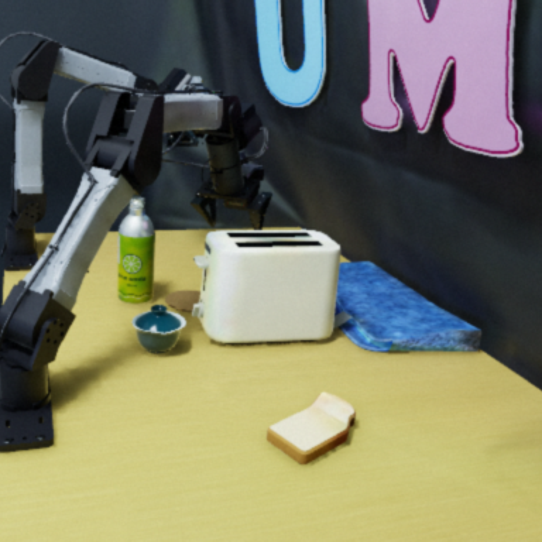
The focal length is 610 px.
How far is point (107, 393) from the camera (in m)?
0.86
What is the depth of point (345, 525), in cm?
64.4
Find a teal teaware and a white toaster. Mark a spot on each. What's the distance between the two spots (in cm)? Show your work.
Teal teaware: pixel (165, 319), depth ≈ 96.3 cm
White toaster: pixel (267, 275), depth ≈ 97.8 cm
Gap across the image ≈ 17.7 cm
Depth gap = 97.8 − 96.3 = 1.5 cm
Distance = √(gap across the image² + depth gap²) = √(17.7² + 1.5²) = 17.8 cm
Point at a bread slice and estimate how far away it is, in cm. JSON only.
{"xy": [298, 438], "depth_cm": 75.1}
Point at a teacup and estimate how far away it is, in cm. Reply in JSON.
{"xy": [146, 342], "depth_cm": 95.9}
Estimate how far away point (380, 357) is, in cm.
100.8
